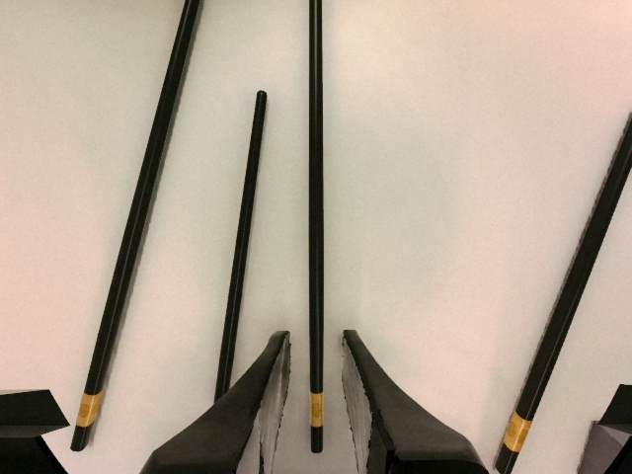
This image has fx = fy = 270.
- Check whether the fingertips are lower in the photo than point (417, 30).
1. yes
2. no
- 1.
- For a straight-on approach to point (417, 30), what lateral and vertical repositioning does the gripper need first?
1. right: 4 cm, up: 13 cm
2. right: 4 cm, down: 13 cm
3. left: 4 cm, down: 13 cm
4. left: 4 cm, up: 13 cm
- 1.
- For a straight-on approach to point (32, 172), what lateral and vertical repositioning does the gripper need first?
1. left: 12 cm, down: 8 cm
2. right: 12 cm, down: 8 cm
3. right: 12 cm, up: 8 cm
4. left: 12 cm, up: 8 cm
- 4.
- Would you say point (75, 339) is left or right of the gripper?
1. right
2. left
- 2.
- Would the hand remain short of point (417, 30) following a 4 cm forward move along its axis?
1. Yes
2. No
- 2.
